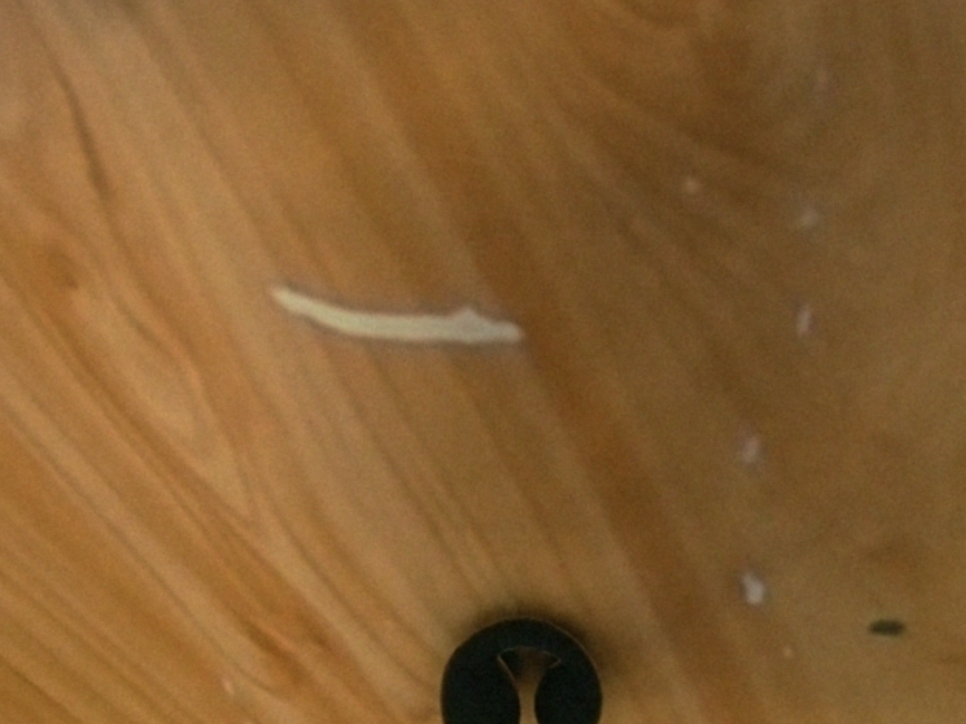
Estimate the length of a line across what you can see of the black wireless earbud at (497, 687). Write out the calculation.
Physical size ≈ 2.6 cm
Endpoints: (439, 697), (597, 672)
Size in pixels = √((597 - 439)² + (697 - 672)²) = 160 px
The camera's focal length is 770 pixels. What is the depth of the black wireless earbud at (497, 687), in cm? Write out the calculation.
Depth = focal length · physical size / size in pixels = 770 · 2.6 / 160 = 12.5 cm
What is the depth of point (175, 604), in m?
0.13
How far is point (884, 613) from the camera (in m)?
0.13
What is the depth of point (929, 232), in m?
0.10
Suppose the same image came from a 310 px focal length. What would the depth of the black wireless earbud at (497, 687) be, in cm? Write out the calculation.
Depth = focal length · physical size / size in pixels = 310 · 2.6 / 160 = 5.0 cm
